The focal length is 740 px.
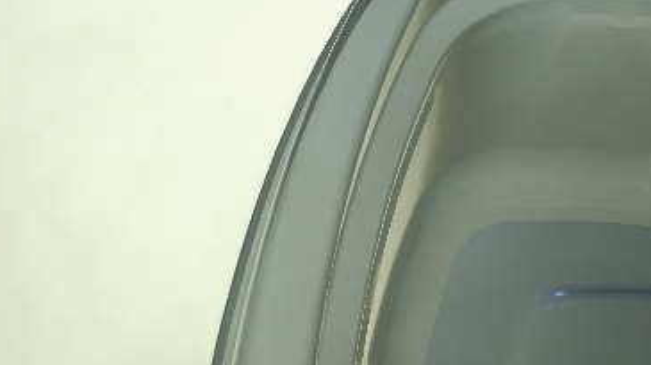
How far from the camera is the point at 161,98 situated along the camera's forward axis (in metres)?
0.161

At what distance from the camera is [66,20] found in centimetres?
16.9

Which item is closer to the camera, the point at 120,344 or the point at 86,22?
the point at 120,344

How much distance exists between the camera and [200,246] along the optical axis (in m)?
0.144

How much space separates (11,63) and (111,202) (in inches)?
1.65

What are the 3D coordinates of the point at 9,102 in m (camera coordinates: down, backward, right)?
(-0.017, -0.155, -0.067)

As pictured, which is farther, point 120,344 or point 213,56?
point 213,56

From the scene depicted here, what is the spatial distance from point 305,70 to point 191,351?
0.071 meters

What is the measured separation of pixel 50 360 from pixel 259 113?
6.7 cm

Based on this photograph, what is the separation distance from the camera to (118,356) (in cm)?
13.1

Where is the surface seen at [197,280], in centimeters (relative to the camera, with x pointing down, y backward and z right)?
(1.9, -14.1, -2.5)

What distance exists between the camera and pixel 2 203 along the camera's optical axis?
0.470 feet

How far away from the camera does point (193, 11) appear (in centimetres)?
17.5

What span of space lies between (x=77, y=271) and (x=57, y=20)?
63 mm

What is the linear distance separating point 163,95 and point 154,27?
0.065ft

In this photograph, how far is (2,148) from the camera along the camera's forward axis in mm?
150

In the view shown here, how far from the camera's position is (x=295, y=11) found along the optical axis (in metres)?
0.180

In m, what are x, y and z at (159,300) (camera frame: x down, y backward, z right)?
(0.022, -0.138, -0.031)

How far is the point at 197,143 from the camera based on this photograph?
157 mm

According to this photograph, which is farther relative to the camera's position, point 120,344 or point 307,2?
point 307,2
